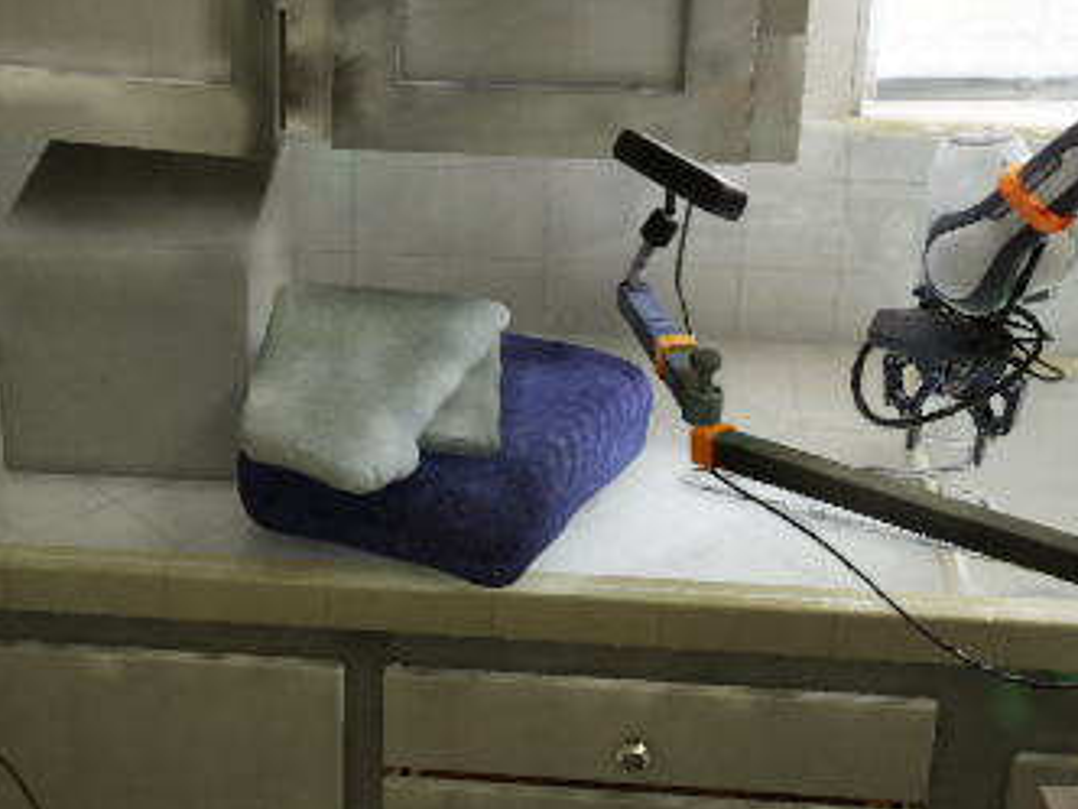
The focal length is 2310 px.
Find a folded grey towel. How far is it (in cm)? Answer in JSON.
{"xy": [391, 372], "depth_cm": 223.7}
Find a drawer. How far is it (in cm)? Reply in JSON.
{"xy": [767, 742], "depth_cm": 217.3}
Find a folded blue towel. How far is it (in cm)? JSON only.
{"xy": [446, 505], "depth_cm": 214.4}
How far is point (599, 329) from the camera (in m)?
2.640
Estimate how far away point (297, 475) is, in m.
2.210
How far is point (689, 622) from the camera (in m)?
2.134
